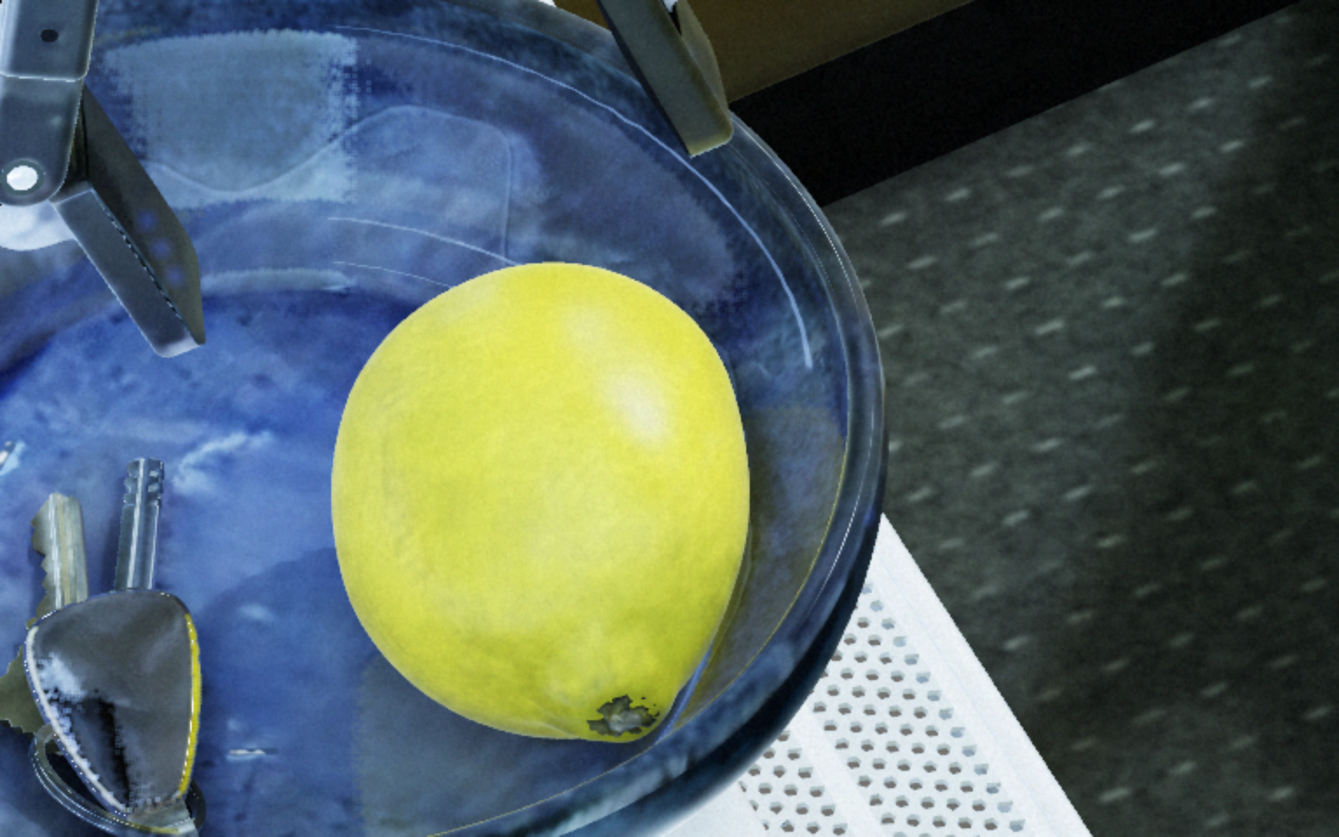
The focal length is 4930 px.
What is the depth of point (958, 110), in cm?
188.0
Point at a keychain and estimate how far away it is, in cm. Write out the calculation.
Location: (128, 705)
Edges: (17, 654), (198, 645)
Apparent span = √((198 - 17)² + (654 - 645)²) = 181 px
Actual span ≈ 2.8 cm
Distance from the camera = focal length · actual span / apparent span = 4930 · 2.8 / 181 = 76.3 cm
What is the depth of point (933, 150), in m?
1.89
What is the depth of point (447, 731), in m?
0.77
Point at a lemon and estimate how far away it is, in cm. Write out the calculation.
Location: (581, 438)
Edges: (523, 735), (556, 263)
Apparent span = √((556 - 523)² + (735 - 263)²) = 473 px
Actual span ≈ 7.1 cm
Distance from the camera = focal length · actual span / apparent span = 4930 · 7.1 / 473 = 74.0 cm
